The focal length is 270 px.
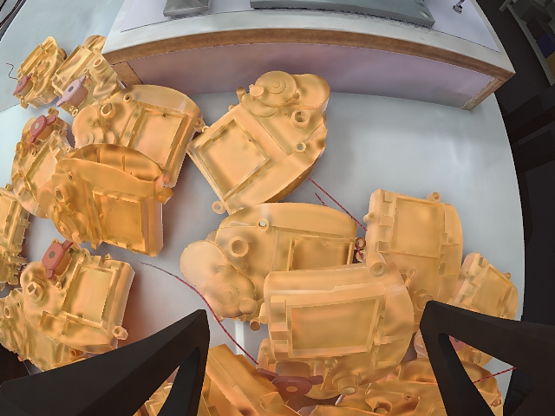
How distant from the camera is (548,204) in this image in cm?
94.3

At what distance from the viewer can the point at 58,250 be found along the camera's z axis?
146 millimetres

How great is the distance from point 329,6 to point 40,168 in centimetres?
25.5

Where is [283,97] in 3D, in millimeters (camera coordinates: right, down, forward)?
(4, -70, 159)

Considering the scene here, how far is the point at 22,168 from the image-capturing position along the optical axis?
0.536 feet

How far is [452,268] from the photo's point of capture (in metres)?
0.148

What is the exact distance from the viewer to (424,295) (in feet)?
0.461

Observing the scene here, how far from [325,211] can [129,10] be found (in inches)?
7.92

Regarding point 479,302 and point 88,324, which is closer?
point 88,324

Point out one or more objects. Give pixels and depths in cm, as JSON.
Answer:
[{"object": "orange gearbox", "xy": [350, 315], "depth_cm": 10.8}]

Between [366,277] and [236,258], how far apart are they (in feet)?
0.245

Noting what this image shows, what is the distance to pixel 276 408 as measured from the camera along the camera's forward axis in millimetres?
96

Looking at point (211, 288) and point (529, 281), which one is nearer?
point (211, 288)

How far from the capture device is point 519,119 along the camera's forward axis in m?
0.452

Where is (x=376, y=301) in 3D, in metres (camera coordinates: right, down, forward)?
(0.042, 0.040, 0.103)

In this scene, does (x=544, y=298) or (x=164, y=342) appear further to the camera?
(x=544, y=298)

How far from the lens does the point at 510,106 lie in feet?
3.402

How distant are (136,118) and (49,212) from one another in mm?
96
